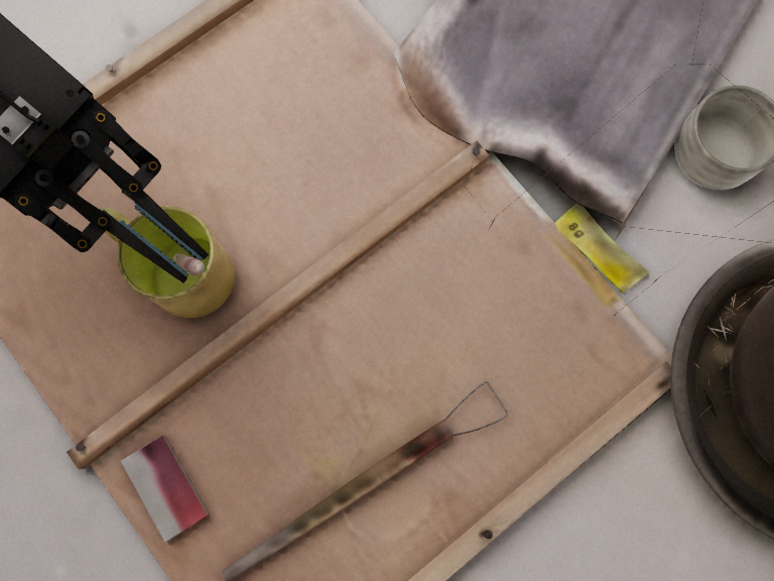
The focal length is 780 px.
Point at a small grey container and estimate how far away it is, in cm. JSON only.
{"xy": [710, 145], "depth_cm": 74.9}
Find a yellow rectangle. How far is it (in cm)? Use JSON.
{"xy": [587, 227], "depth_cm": 73.0}
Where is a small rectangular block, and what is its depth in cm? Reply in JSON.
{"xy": [157, 456], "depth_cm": 67.9}
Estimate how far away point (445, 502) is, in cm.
68.2
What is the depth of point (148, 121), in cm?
75.3
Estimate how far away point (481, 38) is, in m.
0.767
